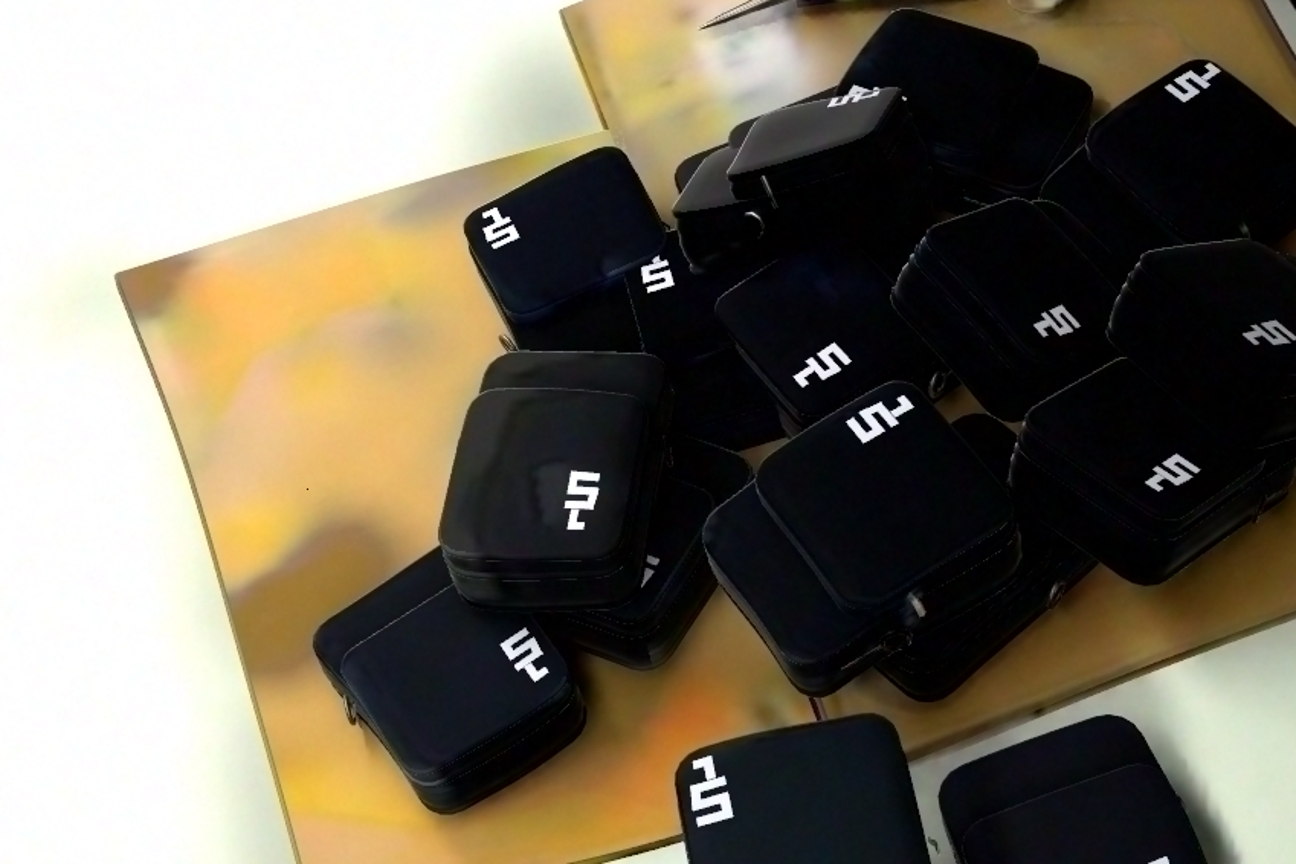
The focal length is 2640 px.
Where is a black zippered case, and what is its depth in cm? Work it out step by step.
Pixel: (528, 451)
Endpoints: (450, 474), (657, 487)
Size in the image = sqrt((657 - 450)^2 + (487 - 474)^2) = 207 px
Actual size ≈ 13.8 cm
Distance from the camera = focal length * actual size / size in the image = 2640 * 13.8 / 207 = 176.0 cm
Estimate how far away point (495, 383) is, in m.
1.820
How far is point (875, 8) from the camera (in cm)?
216.0
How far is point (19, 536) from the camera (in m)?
1.925
